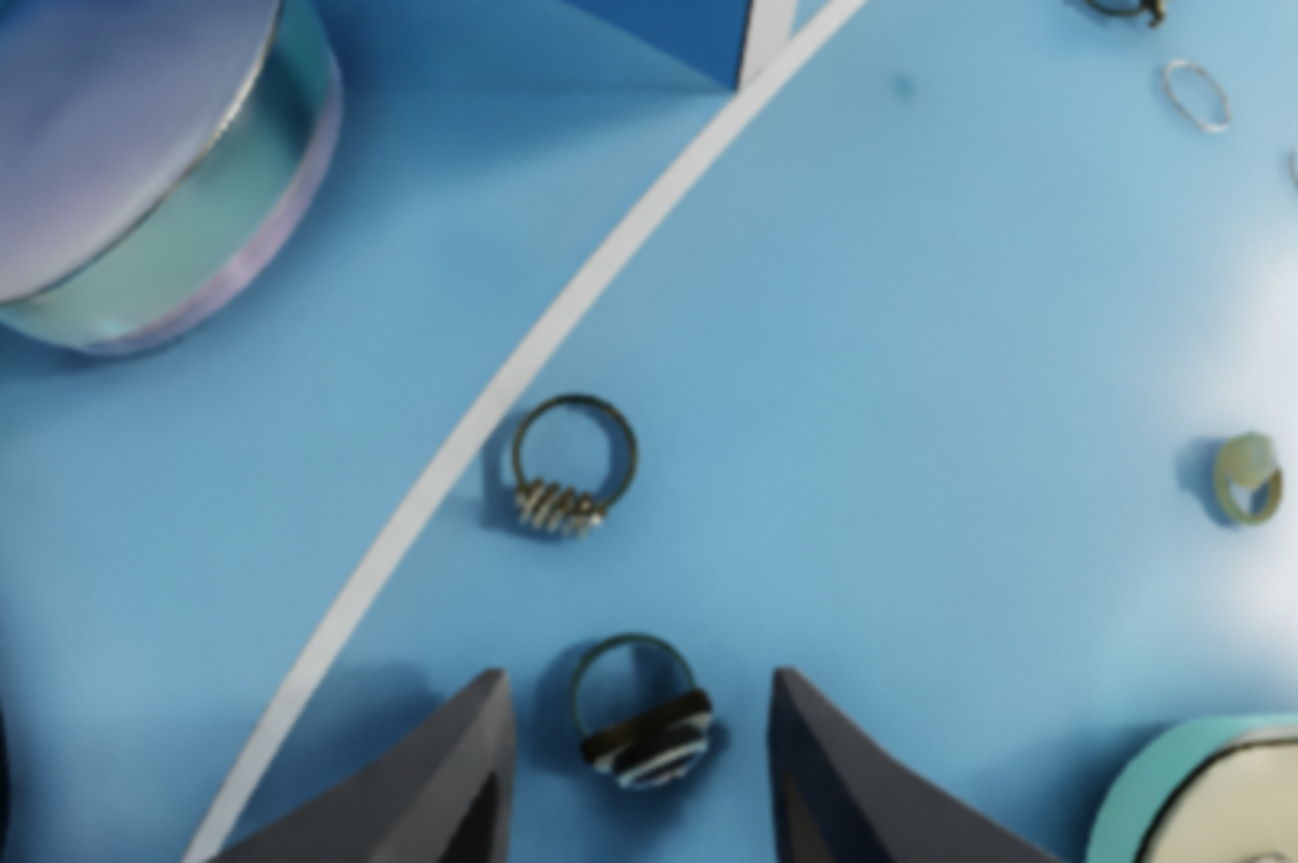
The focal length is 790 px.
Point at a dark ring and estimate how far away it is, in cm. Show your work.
Location: (660, 731)
Endpoints: (620, 632), (660, 781)
Size in pixels = √((660 − 620)² + (781 − 632)²) = 154 px
Actual size ≈ 2.3 cm
Distance = focal length × actual size / size in pixels = 790 × 2.3 / 154 = 11.8 cm
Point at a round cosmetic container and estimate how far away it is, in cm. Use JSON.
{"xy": [173, 43], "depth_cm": 7.6}
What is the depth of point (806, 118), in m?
0.130
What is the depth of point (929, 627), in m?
0.125
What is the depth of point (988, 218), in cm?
13.0
